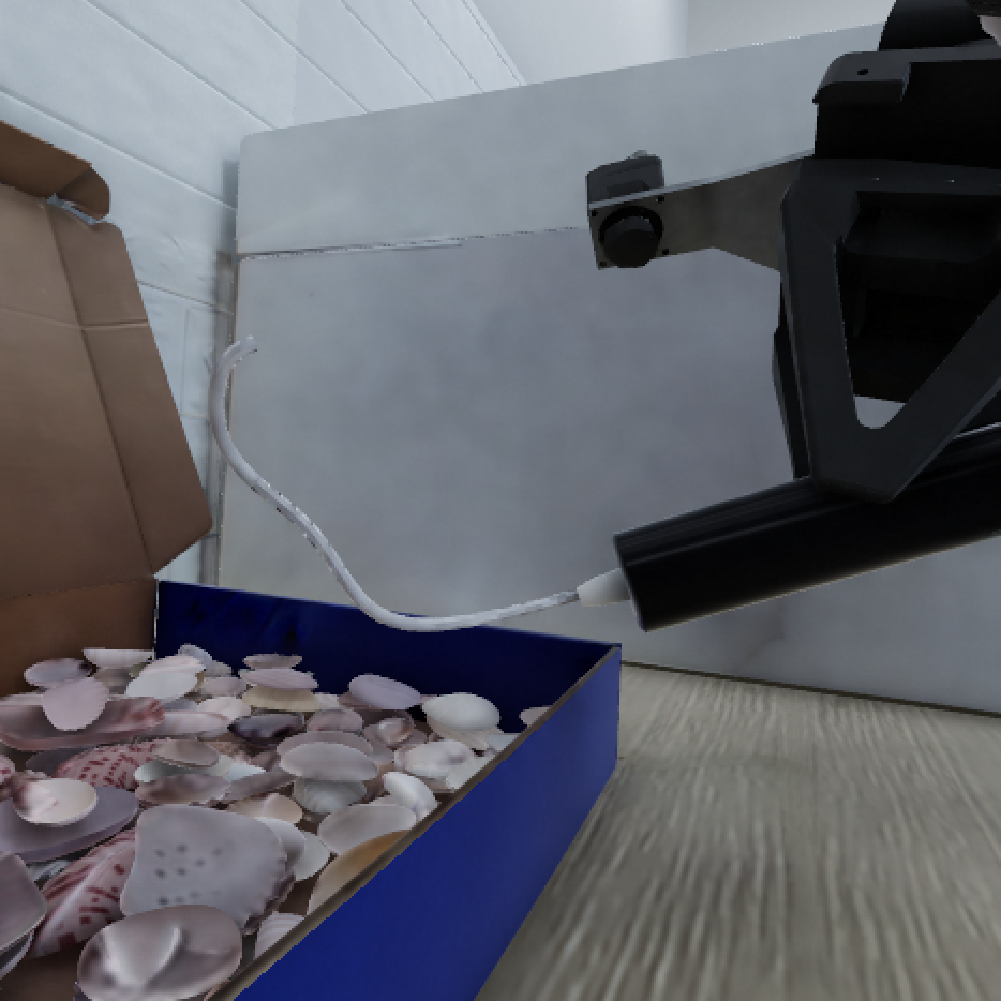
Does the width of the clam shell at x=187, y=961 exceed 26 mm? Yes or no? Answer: No.
